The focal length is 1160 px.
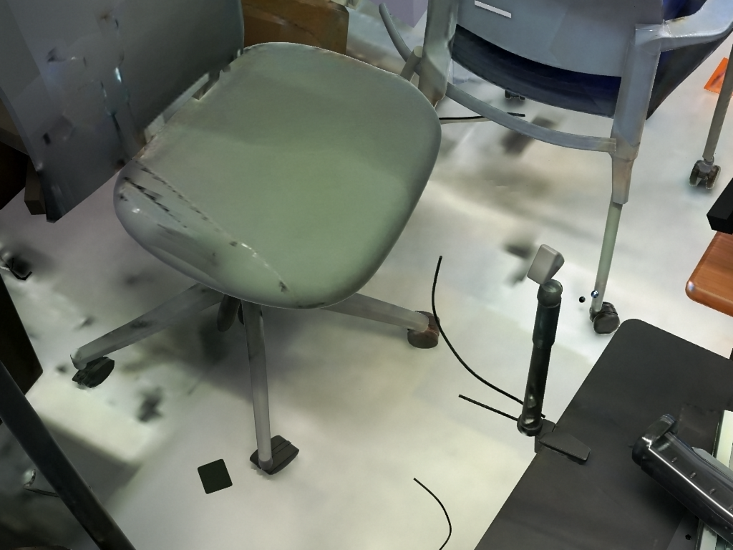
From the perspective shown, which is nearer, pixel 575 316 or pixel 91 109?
pixel 91 109

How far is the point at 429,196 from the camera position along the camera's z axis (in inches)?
98.68

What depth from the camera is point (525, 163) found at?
2556mm

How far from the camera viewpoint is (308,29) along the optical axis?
2598 millimetres

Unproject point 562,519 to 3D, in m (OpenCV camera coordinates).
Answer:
(0.197, 0.246, 1.164)

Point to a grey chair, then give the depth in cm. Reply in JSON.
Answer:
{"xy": [505, 46], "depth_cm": 192.7}

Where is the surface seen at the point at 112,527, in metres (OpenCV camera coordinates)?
(-0.412, 0.408, 1.876)

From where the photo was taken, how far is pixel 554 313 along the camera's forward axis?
1.069 metres

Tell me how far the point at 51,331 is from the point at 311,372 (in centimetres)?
53.9

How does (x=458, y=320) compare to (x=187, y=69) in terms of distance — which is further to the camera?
(x=458, y=320)

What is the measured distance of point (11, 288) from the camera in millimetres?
2400

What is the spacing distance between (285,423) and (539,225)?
70.0 centimetres

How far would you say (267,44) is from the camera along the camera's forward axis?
6.794 feet

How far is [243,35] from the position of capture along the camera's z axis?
1.963 m

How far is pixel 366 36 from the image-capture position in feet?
9.424

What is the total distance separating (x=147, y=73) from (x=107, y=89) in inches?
3.43

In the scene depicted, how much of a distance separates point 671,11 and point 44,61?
42.08 inches

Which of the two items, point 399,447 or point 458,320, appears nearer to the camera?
point 399,447
